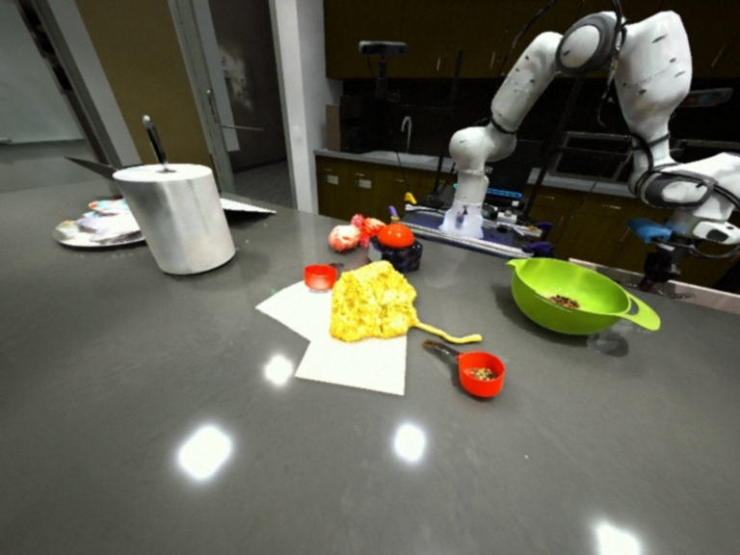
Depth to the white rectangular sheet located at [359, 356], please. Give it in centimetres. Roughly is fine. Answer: 42 centimeters.
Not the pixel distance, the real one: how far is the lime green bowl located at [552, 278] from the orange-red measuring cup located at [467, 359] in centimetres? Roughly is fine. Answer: 34 centimeters.
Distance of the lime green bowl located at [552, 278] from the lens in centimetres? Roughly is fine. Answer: 57 centimeters.
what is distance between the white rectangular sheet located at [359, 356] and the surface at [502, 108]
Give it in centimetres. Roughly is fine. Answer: 82 centimeters.
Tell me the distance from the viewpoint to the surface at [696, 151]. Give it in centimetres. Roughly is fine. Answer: 157 centimeters.
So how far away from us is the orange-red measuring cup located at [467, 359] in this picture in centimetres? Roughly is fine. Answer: 40 centimeters.
